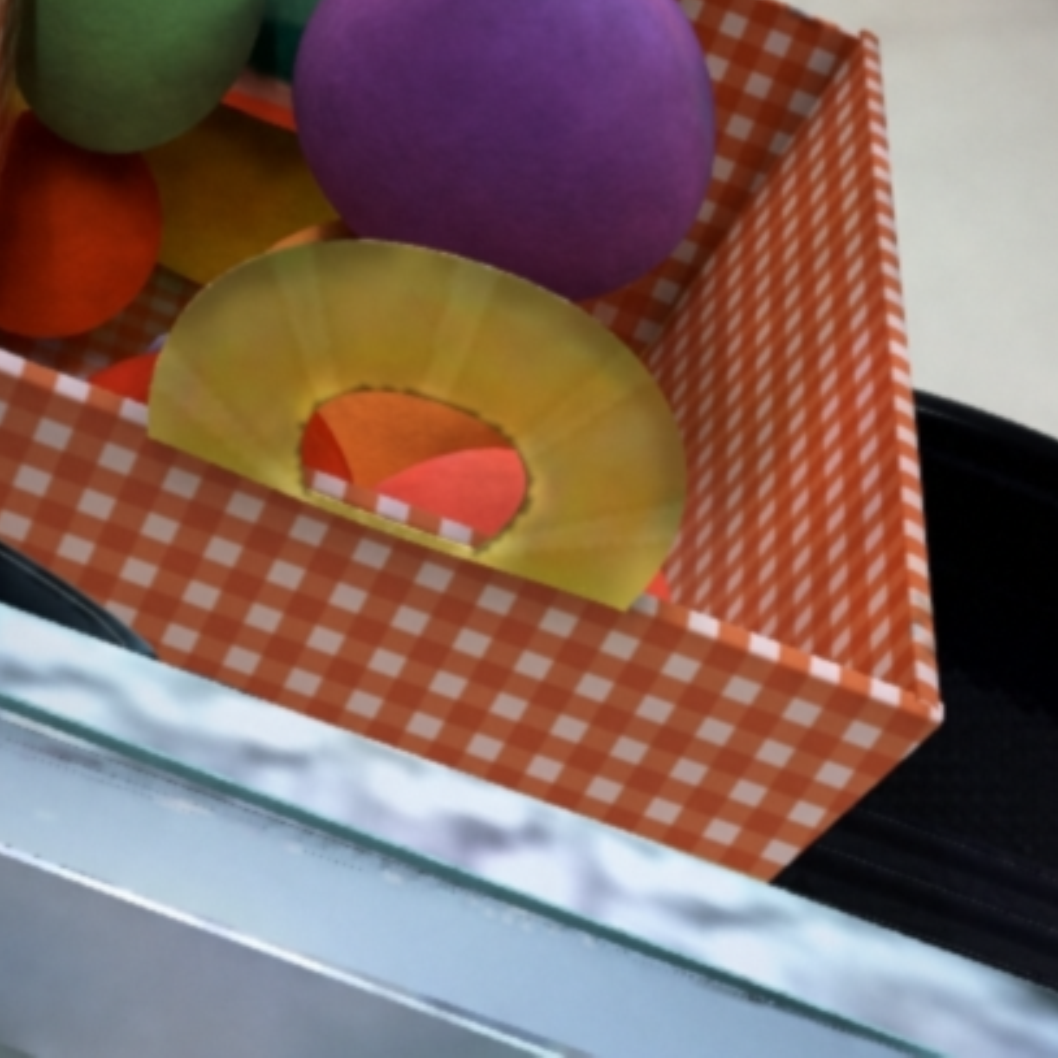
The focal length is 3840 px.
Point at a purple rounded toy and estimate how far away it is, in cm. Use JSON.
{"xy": [518, 149], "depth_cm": 68.4}
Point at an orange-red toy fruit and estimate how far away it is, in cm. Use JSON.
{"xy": [107, 209], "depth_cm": 73.3}
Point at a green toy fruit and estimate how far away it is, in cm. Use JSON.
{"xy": [123, 79], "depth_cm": 70.6}
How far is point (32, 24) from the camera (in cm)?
70.8
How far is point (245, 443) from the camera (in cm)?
55.8
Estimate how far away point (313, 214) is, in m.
0.78
